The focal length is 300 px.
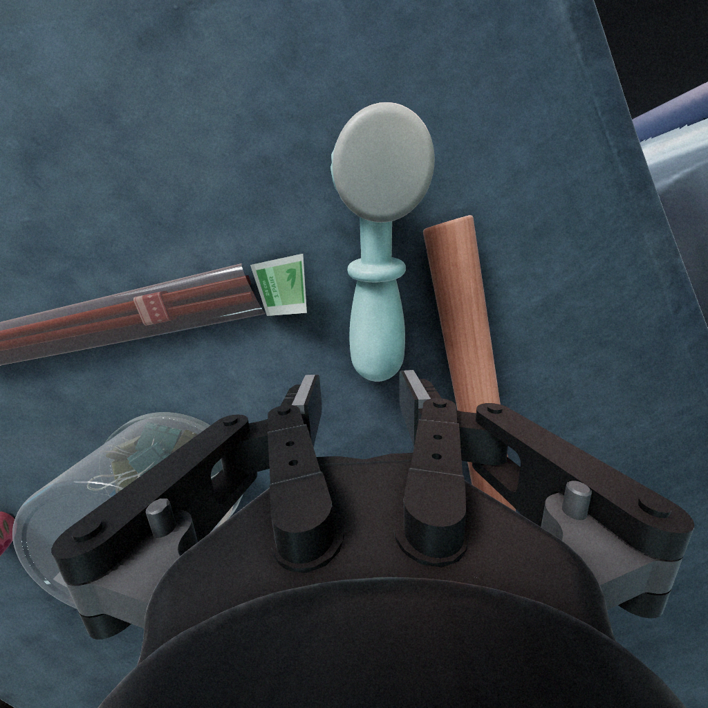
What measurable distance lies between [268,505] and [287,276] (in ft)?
0.405

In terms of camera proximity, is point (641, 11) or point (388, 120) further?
point (641, 11)

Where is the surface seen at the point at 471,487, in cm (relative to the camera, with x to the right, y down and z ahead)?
(2.9, 3.3, 7.5)

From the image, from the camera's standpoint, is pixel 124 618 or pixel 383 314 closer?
pixel 124 618

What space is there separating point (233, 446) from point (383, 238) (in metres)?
0.105

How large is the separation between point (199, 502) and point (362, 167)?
11.5 centimetres

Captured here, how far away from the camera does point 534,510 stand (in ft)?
0.291

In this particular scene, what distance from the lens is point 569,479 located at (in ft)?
0.251

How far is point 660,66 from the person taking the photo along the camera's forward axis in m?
0.272

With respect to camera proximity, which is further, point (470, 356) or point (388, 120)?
point (470, 356)

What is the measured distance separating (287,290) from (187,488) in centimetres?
11.2

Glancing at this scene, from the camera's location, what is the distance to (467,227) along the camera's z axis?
0.148 m

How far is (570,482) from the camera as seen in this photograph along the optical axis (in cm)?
7.3

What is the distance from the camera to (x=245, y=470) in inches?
4.33

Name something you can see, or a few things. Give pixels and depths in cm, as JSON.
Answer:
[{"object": "brown wooden stick", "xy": [468, 353], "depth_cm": 16.7}, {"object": "red brown chopsticks", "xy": [75, 321], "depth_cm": 17.9}, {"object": "teal toy hammer", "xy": [366, 177], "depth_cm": 9.9}]

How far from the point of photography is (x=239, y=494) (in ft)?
0.349

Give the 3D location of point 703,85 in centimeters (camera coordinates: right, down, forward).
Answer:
(45.9, -35.2, 39.7)

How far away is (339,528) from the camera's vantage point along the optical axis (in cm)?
6.4
